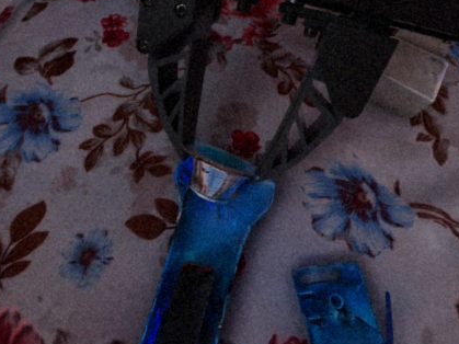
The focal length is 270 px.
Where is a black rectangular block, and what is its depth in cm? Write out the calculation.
Location: (187, 313)
Opposite edges: (167, 308), (202, 318)
Apparent size = √((202 - 167)² + (318 - 308)²) = 36 px
Real size ≈ 1.7 cm
Distance from the camera = focal length · real size / apparent size = 270 · 1.7 / 36 = 12.8 cm
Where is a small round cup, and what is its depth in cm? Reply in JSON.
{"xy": [213, 181], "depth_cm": 14.9}
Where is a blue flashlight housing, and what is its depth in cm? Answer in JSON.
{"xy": [326, 293], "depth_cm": 15.5}
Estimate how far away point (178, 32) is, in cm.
11.9
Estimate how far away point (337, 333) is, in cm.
15.1
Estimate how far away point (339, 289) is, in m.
0.159
